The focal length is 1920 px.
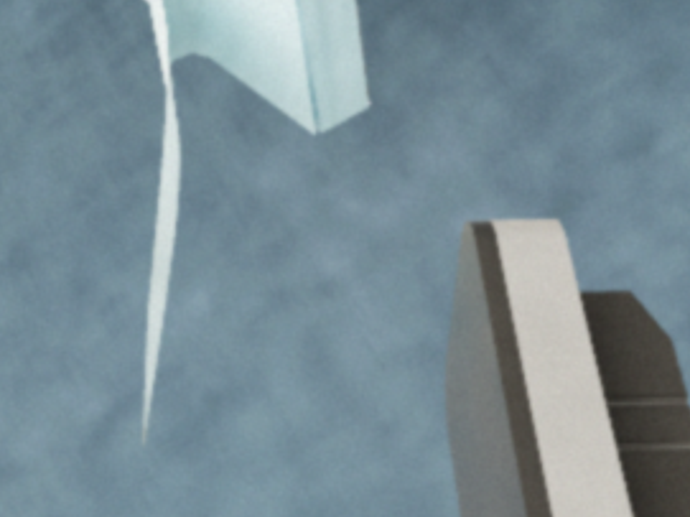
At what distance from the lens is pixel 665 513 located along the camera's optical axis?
0.418 feet

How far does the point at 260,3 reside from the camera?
18.4cm

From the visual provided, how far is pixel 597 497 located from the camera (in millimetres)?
123

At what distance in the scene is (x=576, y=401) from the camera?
12.9 cm

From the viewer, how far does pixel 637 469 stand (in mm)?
130

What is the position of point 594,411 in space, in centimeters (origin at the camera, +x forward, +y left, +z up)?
(12.8, -1.6, -1.0)

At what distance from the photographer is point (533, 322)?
13.4cm

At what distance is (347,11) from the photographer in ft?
0.599

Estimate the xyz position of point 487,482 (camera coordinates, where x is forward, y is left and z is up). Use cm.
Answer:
(13.6, -1.0, -1.6)

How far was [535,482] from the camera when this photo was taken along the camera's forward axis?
123 mm

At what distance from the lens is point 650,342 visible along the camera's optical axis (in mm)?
139

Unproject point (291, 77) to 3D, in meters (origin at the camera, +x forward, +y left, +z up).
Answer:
(0.187, 0.005, 0.018)
